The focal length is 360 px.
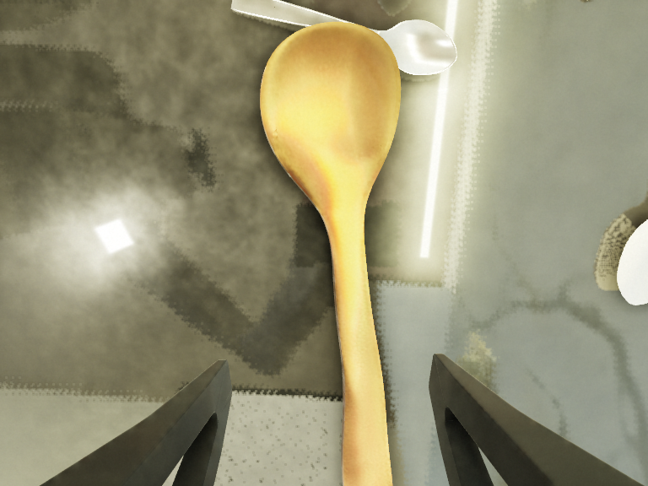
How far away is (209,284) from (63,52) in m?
0.147

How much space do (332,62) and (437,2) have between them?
0.200ft

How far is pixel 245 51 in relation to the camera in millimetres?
185

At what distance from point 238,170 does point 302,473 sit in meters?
0.205

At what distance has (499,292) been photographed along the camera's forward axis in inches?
8.08

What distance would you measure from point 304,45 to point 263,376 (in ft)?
0.621

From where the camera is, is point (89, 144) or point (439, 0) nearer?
point (439, 0)

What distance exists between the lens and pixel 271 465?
24.4cm

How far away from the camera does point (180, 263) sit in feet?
0.703

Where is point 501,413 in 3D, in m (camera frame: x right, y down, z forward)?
(0.036, 0.035, 0.072)

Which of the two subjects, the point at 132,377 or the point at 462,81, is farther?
the point at 132,377

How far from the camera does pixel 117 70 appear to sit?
191 mm

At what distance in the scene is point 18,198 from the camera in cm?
21.2

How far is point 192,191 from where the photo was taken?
20.4cm

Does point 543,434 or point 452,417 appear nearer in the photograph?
point 543,434

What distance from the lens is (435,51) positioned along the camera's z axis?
0.175 metres

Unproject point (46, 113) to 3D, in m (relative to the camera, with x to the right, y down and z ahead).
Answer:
(-0.154, -0.072, 0.199)

